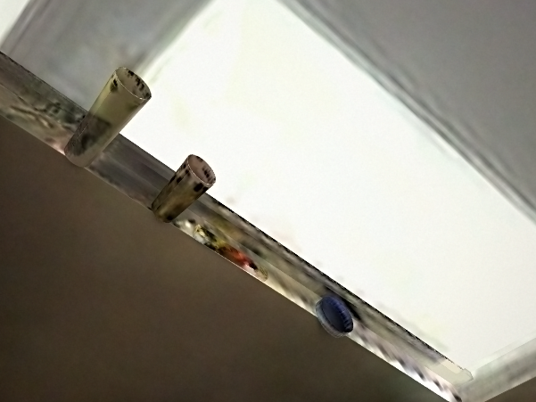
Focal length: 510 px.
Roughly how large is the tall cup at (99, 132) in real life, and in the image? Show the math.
Actual span ~ 17.7 cm
Edges: (78, 165), (138, 75)
Apparent span = sqrt((138 - 78)**2 + (165 - 75)**2) = 108 px
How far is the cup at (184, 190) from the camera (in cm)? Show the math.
Actual span ~ 12.8 cm
Edges: (162, 220), (206, 162)
Apparent span = sqrt((206 - 162)**2 + (220 - 162)**2) = 73 px
Distance = focal length * actual span / apparent span = 510 * 12.8 / 73 = 89.4 cm
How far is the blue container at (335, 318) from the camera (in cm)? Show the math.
Actual span ~ 9.3 cm
Edges: (321, 299), (346, 334)
Apparent span = sqrt((346 - 321)**2 + (334 - 299)**2) = 43 px
Distance = focal length * actual span / apparent span = 510 * 9.3 / 43 = 110.3 cm
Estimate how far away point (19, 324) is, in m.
1.064
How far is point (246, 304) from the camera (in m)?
1.032
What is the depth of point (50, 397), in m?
1.218
